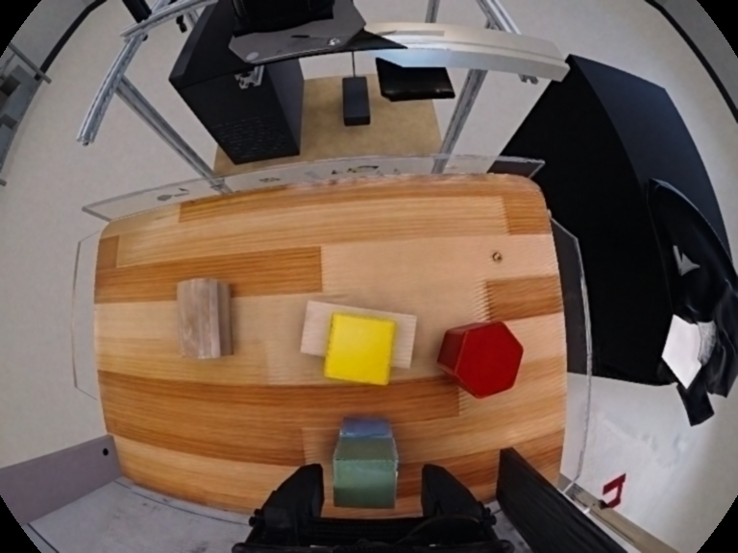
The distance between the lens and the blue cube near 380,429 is 15.4 cm.
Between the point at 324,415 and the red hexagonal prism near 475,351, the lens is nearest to the red hexagonal prism near 475,351.
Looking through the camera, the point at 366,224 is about 19.6 cm away.
